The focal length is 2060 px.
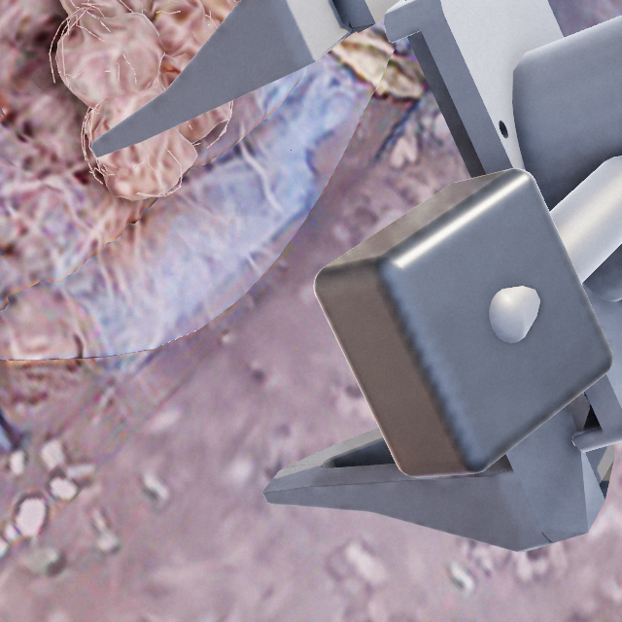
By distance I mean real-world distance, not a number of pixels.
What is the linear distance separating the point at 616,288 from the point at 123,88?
0.301m

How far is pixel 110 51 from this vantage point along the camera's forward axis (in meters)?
0.689

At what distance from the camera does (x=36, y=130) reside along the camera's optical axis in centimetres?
69.6

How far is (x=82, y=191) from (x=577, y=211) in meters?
0.331

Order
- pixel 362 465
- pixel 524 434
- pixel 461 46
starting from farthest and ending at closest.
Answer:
pixel 362 465 → pixel 461 46 → pixel 524 434

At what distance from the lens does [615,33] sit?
0.419m

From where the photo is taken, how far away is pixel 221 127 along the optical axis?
0.733 metres

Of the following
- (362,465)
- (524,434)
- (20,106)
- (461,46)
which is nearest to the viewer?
(524,434)

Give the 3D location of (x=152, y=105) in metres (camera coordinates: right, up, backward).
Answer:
(-0.035, 0.045, -0.452)

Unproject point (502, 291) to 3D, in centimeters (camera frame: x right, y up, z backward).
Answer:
(3.3, 0.3, -35.7)

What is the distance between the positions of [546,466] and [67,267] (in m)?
0.290

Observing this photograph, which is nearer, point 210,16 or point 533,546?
point 533,546

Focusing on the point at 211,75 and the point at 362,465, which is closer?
the point at 211,75

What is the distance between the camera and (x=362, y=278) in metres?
0.348

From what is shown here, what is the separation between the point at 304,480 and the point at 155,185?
0.230m

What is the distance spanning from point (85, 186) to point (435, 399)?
1.180 feet

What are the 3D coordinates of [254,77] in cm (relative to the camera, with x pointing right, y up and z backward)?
(-1.2, 4.9, -42.8)

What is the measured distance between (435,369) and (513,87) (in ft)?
0.325

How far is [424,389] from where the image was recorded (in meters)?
0.349

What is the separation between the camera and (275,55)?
16.58 inches

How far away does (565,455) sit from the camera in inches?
17.08

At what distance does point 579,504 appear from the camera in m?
0.435

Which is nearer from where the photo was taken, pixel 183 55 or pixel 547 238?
pixel 547 238
